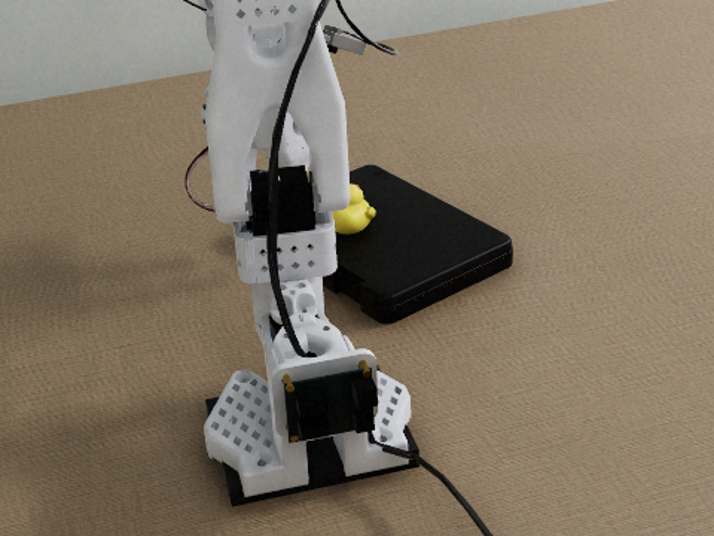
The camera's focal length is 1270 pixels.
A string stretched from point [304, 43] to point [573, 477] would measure 25.7cm.
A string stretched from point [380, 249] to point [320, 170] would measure 18.0cm.
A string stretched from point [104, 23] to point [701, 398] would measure 63.4cm.
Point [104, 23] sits 109.8cm from the camera.
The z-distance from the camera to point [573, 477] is 65.2cm.
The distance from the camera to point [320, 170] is 64.4cm.
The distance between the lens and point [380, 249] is 81.7cm.
